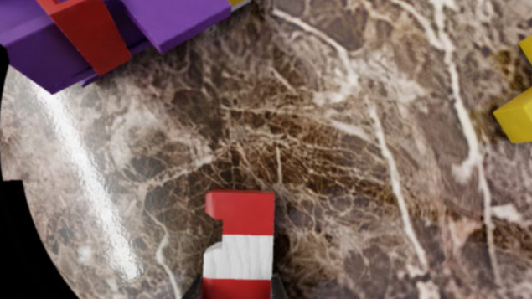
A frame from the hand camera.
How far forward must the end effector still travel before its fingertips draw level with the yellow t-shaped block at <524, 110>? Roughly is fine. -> That'd be 3cm.
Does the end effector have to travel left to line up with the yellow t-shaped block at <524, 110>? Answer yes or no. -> No.
